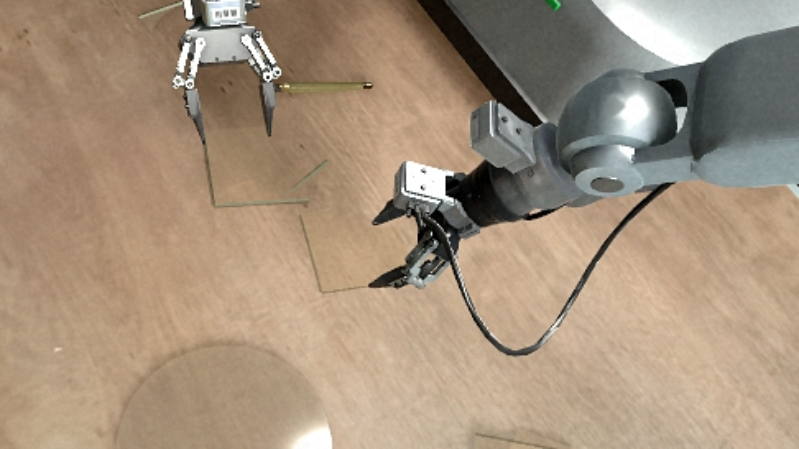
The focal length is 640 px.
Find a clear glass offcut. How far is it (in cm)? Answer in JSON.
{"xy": [239, 158], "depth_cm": 74.3}
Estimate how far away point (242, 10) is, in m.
0.66
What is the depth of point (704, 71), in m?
0.49
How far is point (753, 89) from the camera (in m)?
0.45
